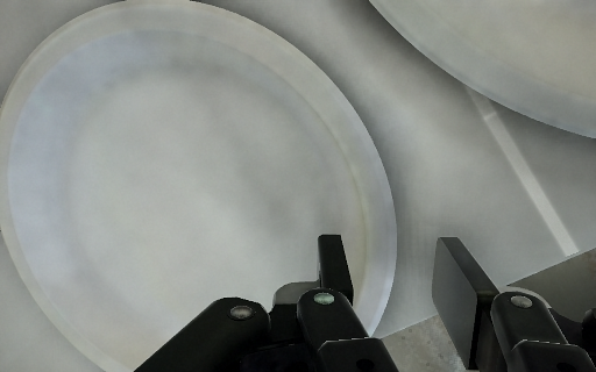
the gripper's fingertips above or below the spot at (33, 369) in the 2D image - above
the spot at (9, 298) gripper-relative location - left: 150mm, down: 43mm and forward: 57mm
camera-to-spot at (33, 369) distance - 245mm
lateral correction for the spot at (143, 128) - left: 80mm
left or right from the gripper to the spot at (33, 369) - left
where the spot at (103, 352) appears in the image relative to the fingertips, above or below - below
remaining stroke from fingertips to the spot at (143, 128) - 36mm
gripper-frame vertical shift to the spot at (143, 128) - up: 35mm
